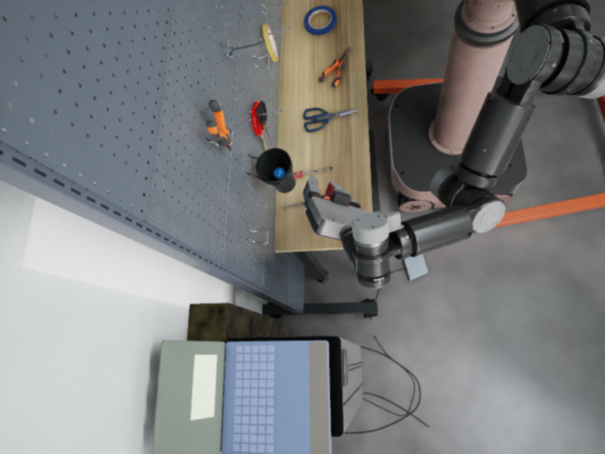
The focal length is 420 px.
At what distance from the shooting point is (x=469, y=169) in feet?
2.53

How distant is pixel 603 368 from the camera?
1574 mm

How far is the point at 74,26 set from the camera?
0.47 meters

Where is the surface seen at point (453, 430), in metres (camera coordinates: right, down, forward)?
(0.578, 0.780, 1.609)

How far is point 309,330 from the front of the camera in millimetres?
1821

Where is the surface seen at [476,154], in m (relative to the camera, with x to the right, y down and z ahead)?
(0.306, -0.128, 0.739)

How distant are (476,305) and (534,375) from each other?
325 mm

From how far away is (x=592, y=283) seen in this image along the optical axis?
1.66m

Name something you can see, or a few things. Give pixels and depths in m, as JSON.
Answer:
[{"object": "black box", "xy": [340, 382], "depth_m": 0.946}, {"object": "blue tape roll", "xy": [321, 31], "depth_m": 1.474}, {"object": "black cup holder", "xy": [269, 161], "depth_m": 1.099}, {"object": "dark blue handled scissors", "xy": [324, 113], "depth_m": 1.378}]

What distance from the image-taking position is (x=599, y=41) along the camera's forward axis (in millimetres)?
660

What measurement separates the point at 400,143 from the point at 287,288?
76.9 centimetres

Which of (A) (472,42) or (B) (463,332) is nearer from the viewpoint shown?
(A) (472,42)

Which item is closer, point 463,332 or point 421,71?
point 463,332

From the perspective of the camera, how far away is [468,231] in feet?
2.41

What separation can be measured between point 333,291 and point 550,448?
0.98m

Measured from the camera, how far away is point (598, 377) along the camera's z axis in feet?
5.15

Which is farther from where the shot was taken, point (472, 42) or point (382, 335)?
point (382, 335)

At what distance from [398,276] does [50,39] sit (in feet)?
5.22
